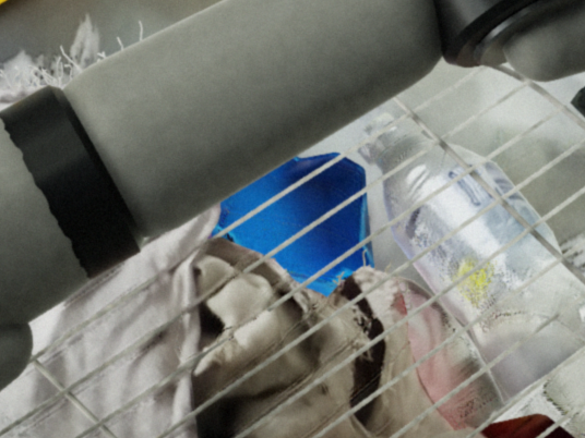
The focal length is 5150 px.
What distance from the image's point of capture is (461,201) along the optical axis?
7.367ft

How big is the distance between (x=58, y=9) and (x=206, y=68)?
0.52 meters

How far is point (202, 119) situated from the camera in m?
1.70

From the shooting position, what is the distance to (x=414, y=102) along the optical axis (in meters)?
2.31

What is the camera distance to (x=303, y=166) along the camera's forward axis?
89.95 inches

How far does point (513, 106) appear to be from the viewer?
2.29m

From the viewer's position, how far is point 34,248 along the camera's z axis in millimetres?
1693

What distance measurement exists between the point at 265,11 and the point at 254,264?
341mm

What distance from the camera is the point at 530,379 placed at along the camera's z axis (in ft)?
7.34

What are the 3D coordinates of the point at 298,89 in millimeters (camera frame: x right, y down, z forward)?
(2, -43, 1701)

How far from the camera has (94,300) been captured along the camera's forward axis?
1.99 meters

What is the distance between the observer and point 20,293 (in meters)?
1.70

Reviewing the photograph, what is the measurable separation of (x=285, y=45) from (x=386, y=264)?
2.092ft

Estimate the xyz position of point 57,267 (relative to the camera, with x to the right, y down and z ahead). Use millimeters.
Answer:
(-77, 16, 1699)

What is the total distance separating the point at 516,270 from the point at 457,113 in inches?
3.91

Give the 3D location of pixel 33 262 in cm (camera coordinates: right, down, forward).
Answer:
(-8.5, 1.4, 169.4)

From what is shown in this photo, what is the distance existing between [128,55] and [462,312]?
0.57 m

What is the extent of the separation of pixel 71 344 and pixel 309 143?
283 millimetres
